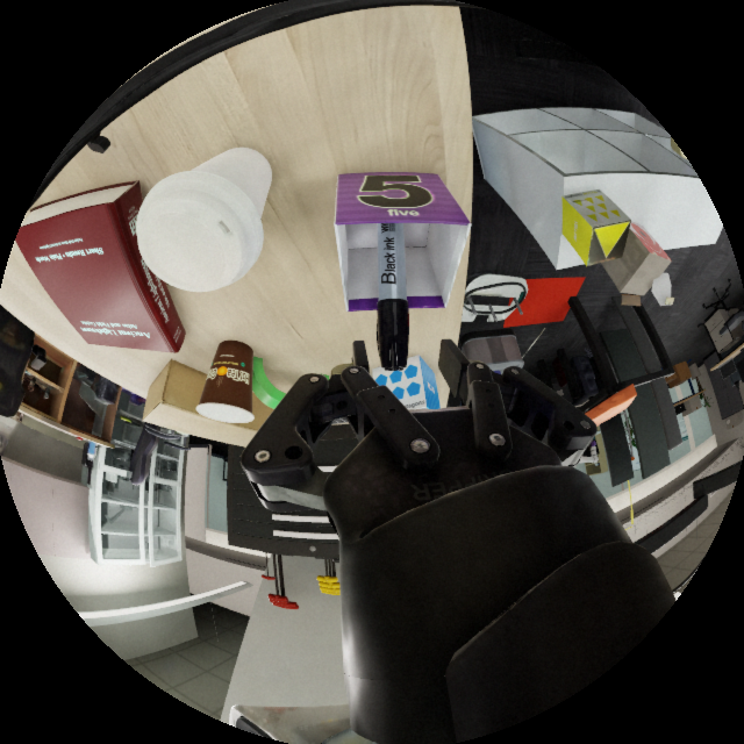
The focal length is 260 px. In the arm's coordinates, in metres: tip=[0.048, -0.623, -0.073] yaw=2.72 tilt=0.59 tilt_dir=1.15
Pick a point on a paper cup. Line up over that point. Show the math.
Paper cup: at (221, 383)
Spot straight below the gripper: (399, 332)
Error right in the picture ≈ -0.216 m
Error up in the picture ≈ -0.152 m
Picture right, in the arm's axes = (cos(yaw), sin(yaw)) = (cos(2.72), sin(2.72)) = (-0.912, 0.409)
Picture up, in the arm's axes = (-sin(yaw), cos(yaw)) = (-0.409, -0.912)
Move = error right × picture right + error up × picture up = -0.216 × (-0.912, 0.409) + (-0.152) × (-0.409, -0.912) = (0.259, 0.050) m
Goal = tip + move = (0.048, -0.623) + (0.259, 0.050) = (0.307, -0.573) m
Distance to move = √(0.259² + 0.050²) = 0.264 m
Lined up before the move (within 0.02 m)? 0.264 ≥ 0.02, so no
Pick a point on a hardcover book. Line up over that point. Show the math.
Hardcover book: at (94, 267)
Spot straight below the gripper: (399, 332)
Error right in the picture ≈ -0.298 m
Error up in the picture ≈ 0.055 m
Picture right, in the arm's axes = (cos(yaw), sin(yaw)) = (cos(2.72), sin(2.72)) = (-0.912, 0.409)
Picture up, in the arm's axes = (-sin(yaw), cos(yaw)) = (-0.409, -0.912)
Move = error right × picture right + error up × picture up = -0.298 × (-0.912, 0.409) + 0.055 × (-0.409, -0.912) = (0.249, -0.172) m
Goal = tip + move = (0.048, -0.623) + (0.249, -0.172) = (0.297, -0.795) m
Distance to move = √(0.249² + (-0.172)²) = 0.303 m
Lined up before the move (within 0.02 m)? 0.303 ≥ 0.02, so no
